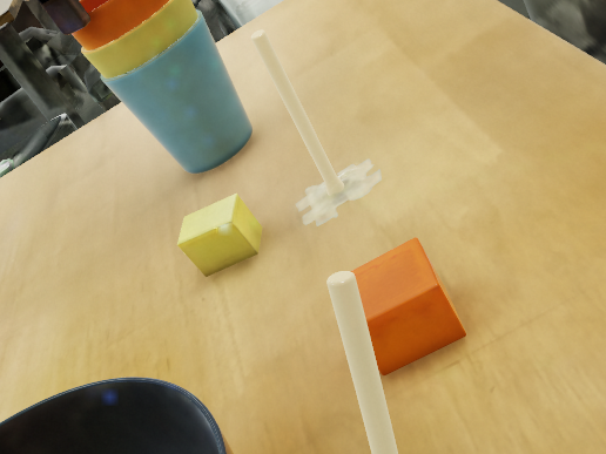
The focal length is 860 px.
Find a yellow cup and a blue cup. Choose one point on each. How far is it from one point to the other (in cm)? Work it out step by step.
Yellow cup: at (127, 46), depth ≈ 51.7 cm
Blue cup: at (161, 94), depth ≈ 53.8 cm
Offset across the image ≈ 2.8 cm
Depth offset = 53.8 − 51.7 = 2.1 cm
Total distance = √(offset across the image² + depth offset²) = √(2.8² + 2.1²) = 3.5 cm
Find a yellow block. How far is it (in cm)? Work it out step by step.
Location: (222, 242)
Opposite edges: (184, 252), (256, 219)
Size in the image = √((256 − 184)² + (252 − 219)²) = 79 px
Real size ≈ 4.5 cm
Depth = focal length × real size / size in the image = 860 × 4.5 / 79 = 49.0 cm
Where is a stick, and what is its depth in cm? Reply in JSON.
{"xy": [375, 428], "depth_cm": 23.5}
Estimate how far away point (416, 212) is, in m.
0.412
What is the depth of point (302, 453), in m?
0.326
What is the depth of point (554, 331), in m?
0.306
